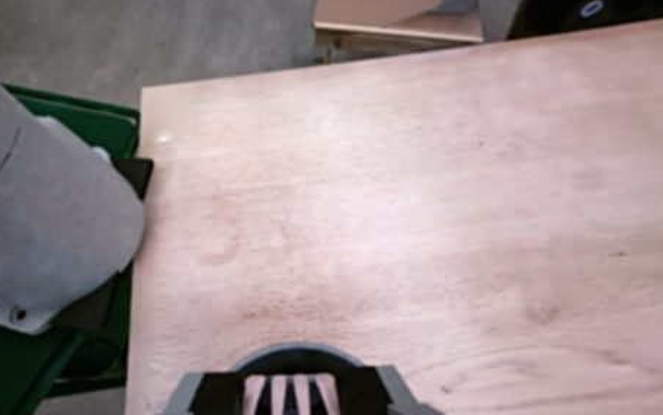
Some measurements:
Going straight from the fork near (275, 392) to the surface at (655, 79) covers 57.3 cm.
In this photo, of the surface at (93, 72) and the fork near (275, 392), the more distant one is the surface at (93, 72).
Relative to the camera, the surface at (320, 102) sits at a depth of 39.0 cm.
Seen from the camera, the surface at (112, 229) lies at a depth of 25.0 cm.
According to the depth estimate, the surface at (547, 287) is 32.5 cm from the camera.
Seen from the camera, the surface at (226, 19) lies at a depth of 151.9 cm.
